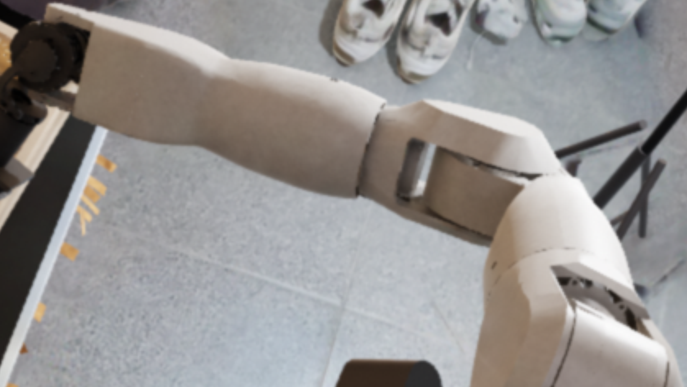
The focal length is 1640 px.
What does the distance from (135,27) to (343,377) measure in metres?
0.763

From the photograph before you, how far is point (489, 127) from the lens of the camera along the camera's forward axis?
1445 mm

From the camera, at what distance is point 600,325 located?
105.8cm

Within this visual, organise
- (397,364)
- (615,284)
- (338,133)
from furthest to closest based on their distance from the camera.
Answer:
(338,133) > (615,284) > (397,364)

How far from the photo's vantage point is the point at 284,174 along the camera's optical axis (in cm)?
148.2

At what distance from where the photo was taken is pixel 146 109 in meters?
1.486

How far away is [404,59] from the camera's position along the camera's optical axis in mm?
2846

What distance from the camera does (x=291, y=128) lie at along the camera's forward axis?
1458mm

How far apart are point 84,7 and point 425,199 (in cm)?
104.8

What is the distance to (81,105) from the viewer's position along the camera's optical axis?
1.507 m

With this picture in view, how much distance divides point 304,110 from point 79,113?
0.216 meters

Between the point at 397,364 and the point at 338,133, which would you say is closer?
the point at 397,364

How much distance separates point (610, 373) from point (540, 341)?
48mm

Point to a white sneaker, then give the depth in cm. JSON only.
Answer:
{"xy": [450, 7], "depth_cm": 287.4}

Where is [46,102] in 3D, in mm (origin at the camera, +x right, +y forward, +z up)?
(-279, 1533, 86)

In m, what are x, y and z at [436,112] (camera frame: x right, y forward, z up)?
(0.083, 1.460, 0.072)

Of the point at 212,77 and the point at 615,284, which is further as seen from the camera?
the point at 212,77

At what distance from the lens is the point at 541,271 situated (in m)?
1.146
